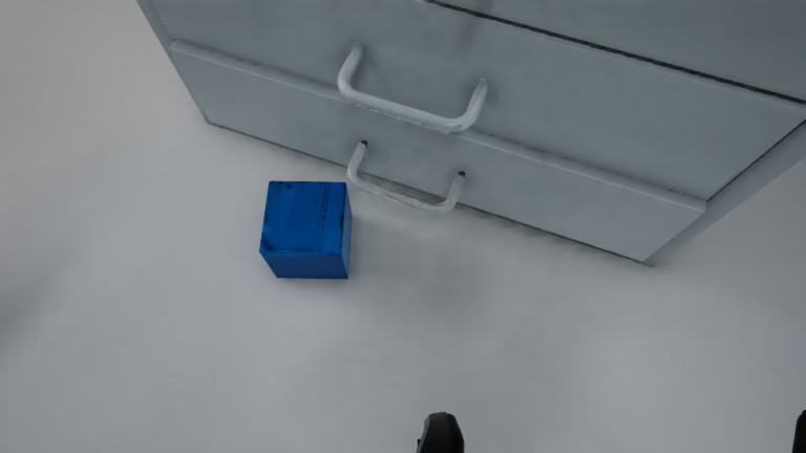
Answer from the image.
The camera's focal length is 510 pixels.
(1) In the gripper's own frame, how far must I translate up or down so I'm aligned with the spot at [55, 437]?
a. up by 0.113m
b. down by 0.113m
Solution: b.
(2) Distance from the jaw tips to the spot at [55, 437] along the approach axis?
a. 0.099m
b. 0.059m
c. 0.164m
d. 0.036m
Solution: c.
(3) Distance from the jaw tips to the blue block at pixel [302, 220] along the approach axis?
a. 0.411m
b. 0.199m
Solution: b.
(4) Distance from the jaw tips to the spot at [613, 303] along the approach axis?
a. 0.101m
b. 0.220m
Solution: b.
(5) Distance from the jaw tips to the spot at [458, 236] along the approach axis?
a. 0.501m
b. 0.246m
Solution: b.
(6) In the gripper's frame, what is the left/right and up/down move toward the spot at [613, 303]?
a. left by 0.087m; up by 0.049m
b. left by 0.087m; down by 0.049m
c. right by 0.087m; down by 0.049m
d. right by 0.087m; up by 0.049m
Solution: c.
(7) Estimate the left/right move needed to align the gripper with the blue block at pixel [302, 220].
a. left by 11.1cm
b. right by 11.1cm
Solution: a.
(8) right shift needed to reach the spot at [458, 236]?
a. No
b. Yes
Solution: a.
